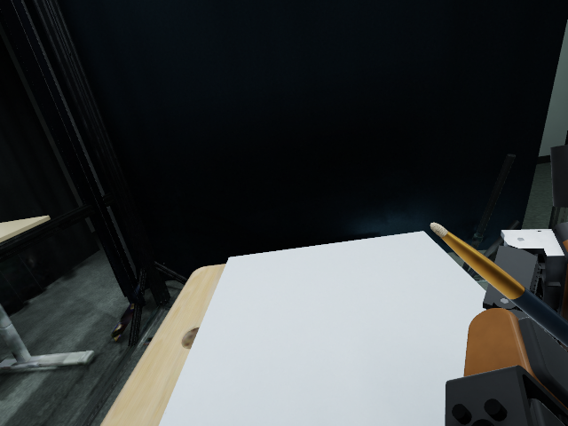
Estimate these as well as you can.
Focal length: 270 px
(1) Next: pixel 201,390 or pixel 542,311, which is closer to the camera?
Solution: pixel 542,311
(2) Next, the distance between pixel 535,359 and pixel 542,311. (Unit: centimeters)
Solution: 4.2
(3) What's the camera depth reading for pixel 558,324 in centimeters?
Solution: 10.0
